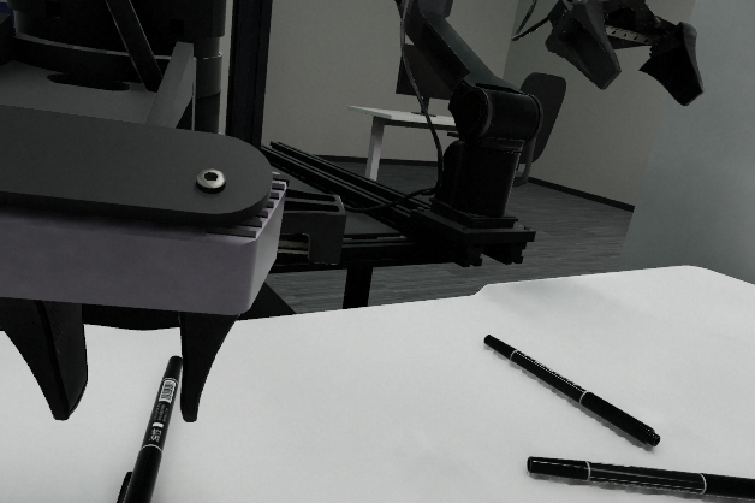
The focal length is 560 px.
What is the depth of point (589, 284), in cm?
63.6
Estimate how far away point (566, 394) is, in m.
0.377
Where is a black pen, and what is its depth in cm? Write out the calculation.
Location: (681, 478)
Edges: (526, 464), (706, 484)
Apparent span = √((706 - 526)² + (484 - 464)²) = 181 px
Physical span ≈ 9.5 cm
Depth = focal length × physical span / apparent span = 560 × 9.5 / 181 = 29.4 cm
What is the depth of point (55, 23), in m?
0.136
